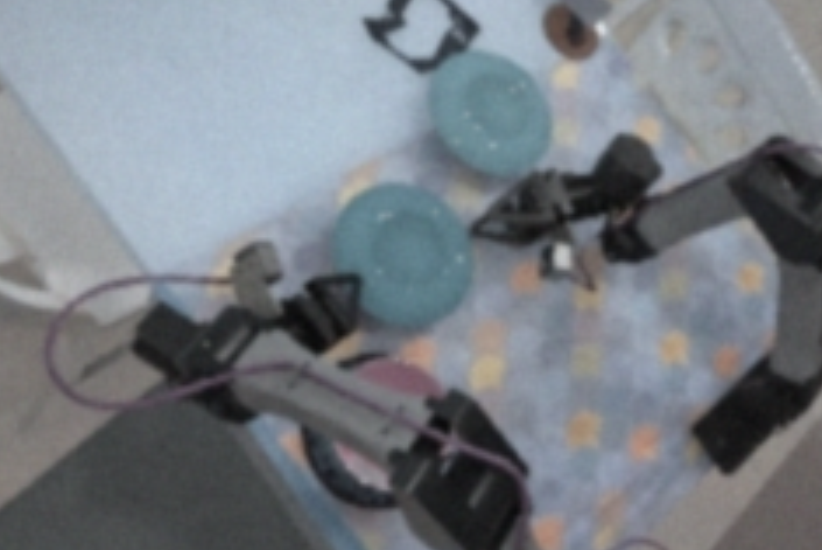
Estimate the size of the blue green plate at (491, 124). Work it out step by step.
Physical span ≈ 17.7 cm
Edge pixels: (441, 63), (538, 160)
Span in pixels = √((538 - 441)² + (160 - 63)²) = 137 px
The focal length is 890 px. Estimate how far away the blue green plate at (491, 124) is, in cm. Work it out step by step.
Depth = focal length × physical span / span in pixels = 890 × 17.7 / 137 = 115.0 cm
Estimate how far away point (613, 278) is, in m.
1.253
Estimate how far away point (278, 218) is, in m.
1.065
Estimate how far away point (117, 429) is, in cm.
121.1
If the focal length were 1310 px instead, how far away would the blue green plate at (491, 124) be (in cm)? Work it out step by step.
Depth = focal length × physical span / span in pixels = 1310 × 17.7 / 137 = 169.2 cm
